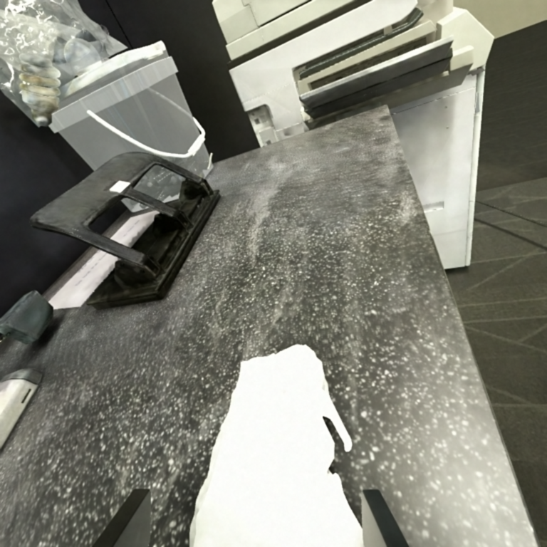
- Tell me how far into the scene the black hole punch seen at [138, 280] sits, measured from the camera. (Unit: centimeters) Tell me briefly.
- The black hole punch seen at [138, 280] sits about 36.6 centimeters away.
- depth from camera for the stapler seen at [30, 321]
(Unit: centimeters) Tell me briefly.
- 37.1 centimeters from the camera.
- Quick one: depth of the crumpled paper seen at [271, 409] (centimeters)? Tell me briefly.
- Its depth is about 15.7 centimeters.
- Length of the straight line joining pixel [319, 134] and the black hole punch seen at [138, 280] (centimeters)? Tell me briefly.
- That's roughly 46.6 centimeters.
